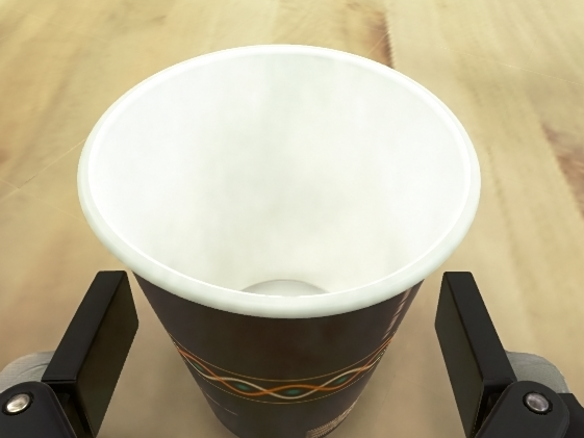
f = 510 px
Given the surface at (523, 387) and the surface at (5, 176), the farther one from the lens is the surface at (5, 176).
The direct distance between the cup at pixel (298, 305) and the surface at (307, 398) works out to 0.058 meters.
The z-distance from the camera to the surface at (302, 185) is 0.175 meters.
